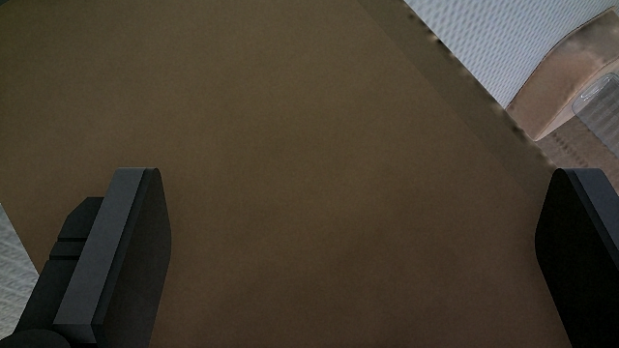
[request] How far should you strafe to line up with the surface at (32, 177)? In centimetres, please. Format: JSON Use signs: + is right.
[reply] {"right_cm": -8.2}
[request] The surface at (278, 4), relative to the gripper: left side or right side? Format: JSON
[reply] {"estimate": "left"}
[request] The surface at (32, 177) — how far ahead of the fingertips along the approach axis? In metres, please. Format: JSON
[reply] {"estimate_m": 0.040}
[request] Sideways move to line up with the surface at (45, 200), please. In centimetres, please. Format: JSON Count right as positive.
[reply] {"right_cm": -7.8}
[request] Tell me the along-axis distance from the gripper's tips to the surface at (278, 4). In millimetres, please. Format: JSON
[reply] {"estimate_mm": 77}
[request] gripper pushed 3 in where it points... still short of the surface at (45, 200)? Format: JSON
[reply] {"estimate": false}
